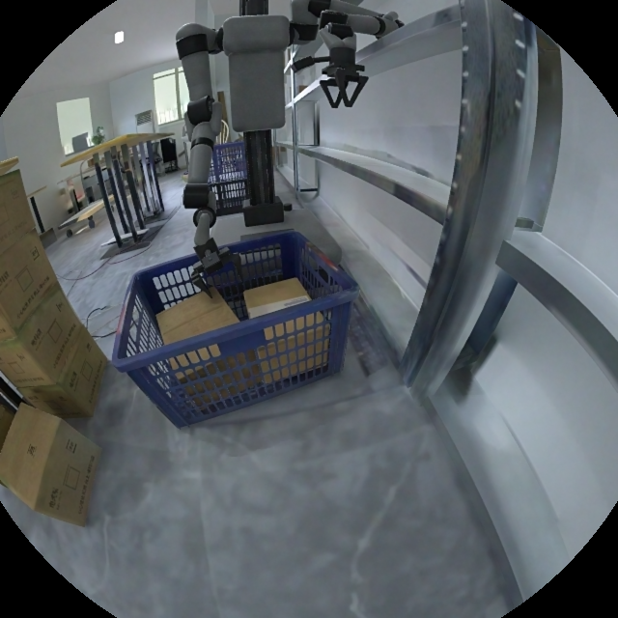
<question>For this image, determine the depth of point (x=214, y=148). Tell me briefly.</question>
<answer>Looks like 136.0 centimeters.</answer>
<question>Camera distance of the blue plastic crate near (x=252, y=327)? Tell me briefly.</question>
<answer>40.8 centimeters, roughly.</answer>
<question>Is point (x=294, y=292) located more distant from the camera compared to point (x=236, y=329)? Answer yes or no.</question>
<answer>Yes.</answer>
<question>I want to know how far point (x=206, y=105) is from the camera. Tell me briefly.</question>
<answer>46.8 centimeters.</answer>
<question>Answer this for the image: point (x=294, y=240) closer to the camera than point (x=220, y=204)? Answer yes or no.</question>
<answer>Yes.</answer>
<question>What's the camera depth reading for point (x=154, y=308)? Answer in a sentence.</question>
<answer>It's 63.4 centimeters away.</answer>
